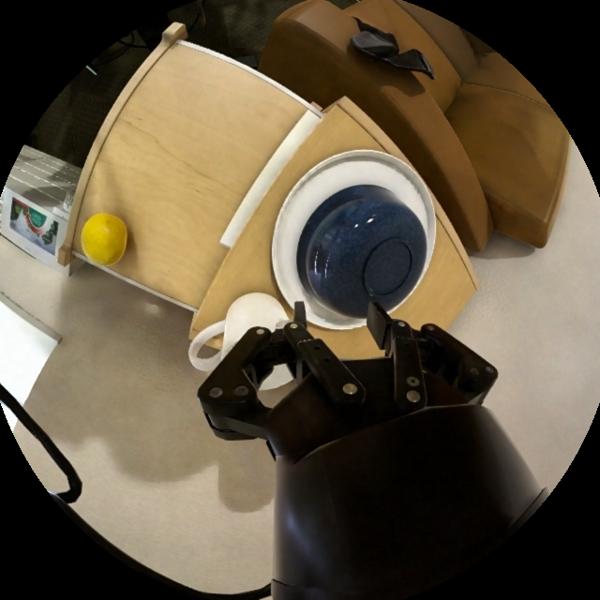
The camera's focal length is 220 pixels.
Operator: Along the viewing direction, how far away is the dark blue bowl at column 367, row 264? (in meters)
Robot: 0.220 meters
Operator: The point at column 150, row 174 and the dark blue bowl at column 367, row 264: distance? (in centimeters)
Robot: 28.8 centimeters
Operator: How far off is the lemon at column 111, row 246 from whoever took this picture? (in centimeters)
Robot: 18.2 centimeters
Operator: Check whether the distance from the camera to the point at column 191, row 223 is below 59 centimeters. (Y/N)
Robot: Y
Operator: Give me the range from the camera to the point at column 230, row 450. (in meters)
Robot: 0.269 meters
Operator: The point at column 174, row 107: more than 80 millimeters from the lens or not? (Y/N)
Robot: Y
